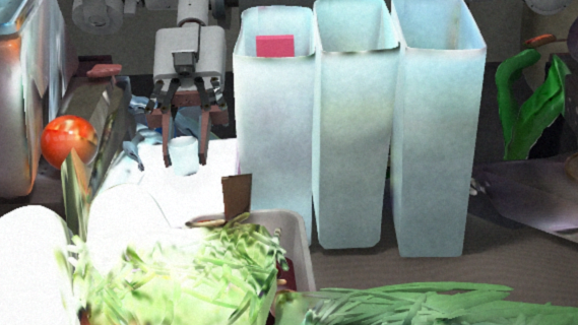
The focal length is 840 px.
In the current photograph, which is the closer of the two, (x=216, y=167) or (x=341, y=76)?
(x=341, y=76)

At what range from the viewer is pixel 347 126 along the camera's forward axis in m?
0.85

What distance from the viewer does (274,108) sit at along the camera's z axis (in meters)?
0.83

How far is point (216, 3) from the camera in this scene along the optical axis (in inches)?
54.40

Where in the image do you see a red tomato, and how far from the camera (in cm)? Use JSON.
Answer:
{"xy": [52, 143], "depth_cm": 88.3}

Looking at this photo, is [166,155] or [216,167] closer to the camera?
[166,155]

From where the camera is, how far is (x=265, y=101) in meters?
0.82

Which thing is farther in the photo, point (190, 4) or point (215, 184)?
point (190, 4)

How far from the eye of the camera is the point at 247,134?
2.792 ft

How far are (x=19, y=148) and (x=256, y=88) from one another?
0.25m

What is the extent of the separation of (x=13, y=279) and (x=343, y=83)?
0.35m

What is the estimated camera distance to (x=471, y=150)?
86.5 centimetres

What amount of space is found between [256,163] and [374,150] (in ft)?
0.40

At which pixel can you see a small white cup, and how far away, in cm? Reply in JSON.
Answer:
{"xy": [185, 155], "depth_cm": 92.6}

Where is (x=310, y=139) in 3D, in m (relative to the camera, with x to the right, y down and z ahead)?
(0.022, -0.023, 0.861)

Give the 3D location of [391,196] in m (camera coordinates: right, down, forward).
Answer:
(0.124, 0.041, 1.021)

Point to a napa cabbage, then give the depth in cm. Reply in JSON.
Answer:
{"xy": [106, 214], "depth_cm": 77.3}

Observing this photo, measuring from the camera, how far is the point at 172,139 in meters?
0.95

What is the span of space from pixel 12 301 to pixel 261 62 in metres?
0.31

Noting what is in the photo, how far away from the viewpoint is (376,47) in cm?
96.2
